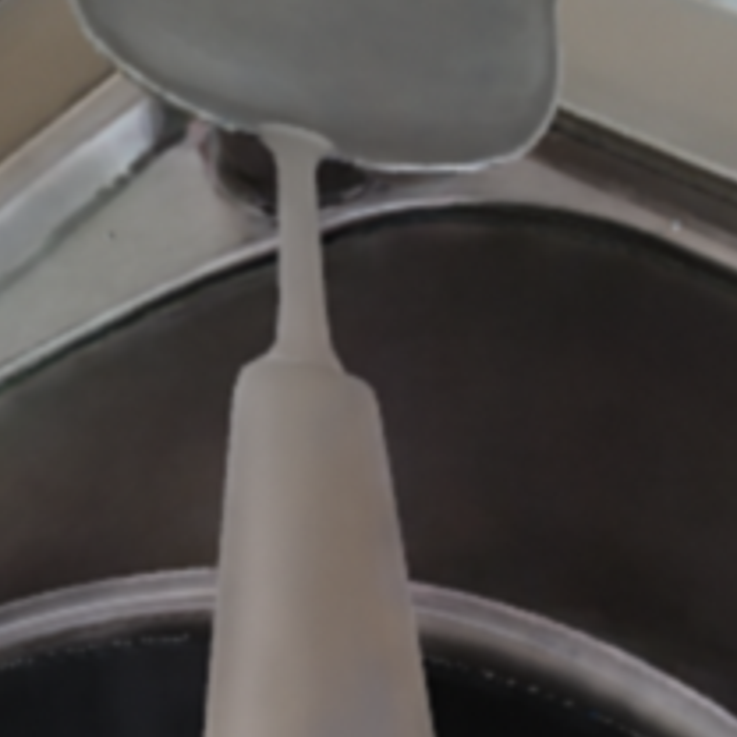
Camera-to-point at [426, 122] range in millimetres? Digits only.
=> 398
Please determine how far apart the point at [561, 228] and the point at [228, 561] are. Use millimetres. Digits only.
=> 330
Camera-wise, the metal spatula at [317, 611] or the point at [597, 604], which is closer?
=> metal spatula at [317, 611]
